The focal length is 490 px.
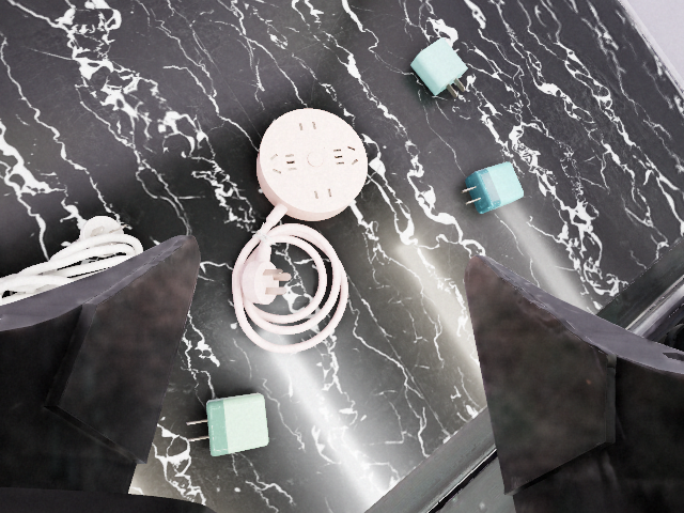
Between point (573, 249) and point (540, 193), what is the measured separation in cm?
7.1

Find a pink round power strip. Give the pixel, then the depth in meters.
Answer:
(316, 187), 0.442 meters

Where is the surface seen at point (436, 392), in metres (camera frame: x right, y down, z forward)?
(0.089, 0.129, 0.464)

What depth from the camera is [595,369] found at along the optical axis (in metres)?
0.08

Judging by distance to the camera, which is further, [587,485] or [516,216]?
[516,216]

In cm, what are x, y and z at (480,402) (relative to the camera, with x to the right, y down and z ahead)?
(13.4, 14.1, 47.4)

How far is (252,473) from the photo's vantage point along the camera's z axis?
1.336 ft

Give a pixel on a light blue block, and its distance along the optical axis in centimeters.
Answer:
[491, 180], 49.6 centimeters

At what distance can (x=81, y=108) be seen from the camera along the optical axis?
43.0 cm

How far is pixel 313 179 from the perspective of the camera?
44.2 centimetres

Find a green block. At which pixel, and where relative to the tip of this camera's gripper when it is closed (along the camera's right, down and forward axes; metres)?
(237, 423), offset (-0.080, 0.136, 0.241)

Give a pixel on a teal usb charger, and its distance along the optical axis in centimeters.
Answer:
(440, 60), 50.9 centimeters

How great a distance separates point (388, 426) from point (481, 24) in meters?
0.46

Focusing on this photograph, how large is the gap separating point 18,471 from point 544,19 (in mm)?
680

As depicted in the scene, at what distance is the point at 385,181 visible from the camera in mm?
495

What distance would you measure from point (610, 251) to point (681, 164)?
0.17 meters

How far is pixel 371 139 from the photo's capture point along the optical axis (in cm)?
50.0

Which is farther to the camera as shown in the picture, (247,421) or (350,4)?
(350,4)

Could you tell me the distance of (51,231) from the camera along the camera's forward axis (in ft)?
1.32

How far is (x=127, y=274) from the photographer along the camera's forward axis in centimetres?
10.9

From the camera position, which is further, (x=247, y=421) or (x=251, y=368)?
(x=251, y=368)
